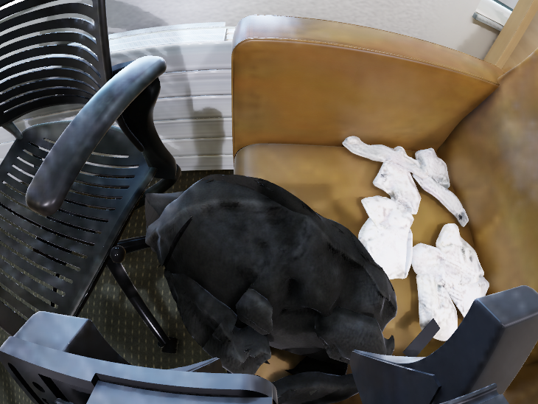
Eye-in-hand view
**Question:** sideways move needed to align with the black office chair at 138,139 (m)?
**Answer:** 0.220 metres left, roughly.

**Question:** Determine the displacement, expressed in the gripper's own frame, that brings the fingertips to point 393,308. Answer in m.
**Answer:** Using the gripper's own axes, the move from the fingertips to point 393,308 is 0.138 metres right, 0.089 metres down and 0.142 metres forward.

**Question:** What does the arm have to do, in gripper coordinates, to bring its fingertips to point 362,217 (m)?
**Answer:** The gripper should go 0.161 metres right, 0.058 metres down and 0.373 metres forward.

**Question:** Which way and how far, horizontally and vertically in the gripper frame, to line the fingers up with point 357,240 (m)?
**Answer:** To line the gripper up with point 357,240 in its own frame, it should move 0.095 metres right and 0.018 metres down.

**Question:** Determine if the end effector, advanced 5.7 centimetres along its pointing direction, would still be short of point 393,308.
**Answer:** Yep

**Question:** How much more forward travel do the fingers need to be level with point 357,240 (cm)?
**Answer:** Roughly 19.2 centimetres ahead of the tips.

